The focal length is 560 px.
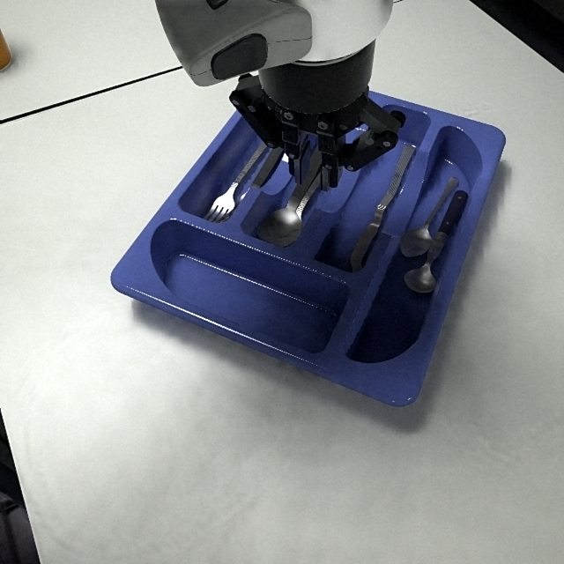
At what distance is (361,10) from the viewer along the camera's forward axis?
28.3cm

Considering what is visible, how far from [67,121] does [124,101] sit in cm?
7.3

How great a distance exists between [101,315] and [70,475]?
0.477 feet

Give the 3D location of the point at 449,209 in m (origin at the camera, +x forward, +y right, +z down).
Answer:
(0.581, 0.174, -0.075)

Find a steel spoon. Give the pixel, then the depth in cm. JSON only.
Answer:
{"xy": [415, 239], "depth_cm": 56.9}

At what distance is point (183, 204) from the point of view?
1.804 feet

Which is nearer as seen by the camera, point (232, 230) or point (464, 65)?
point (232, 230)

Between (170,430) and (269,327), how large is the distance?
0.411 ft

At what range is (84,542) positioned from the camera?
415mm

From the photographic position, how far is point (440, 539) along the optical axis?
16.40 inches

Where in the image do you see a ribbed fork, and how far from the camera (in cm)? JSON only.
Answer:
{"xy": [221, 203], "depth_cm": 59.3}

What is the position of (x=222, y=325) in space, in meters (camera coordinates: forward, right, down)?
(0.463, -0.049, 0.036)

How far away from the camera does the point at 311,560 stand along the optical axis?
40.9 cm

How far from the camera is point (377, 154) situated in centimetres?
40.8

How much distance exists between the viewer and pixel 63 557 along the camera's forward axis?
1.343 ft

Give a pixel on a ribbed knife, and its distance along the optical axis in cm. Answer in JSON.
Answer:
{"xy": [357, 255], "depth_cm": 55.5}

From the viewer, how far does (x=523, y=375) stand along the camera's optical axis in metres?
0.49

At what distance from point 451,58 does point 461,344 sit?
16.88 inches

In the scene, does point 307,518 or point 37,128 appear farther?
point 37,128

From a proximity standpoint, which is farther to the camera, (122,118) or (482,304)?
(122,118)
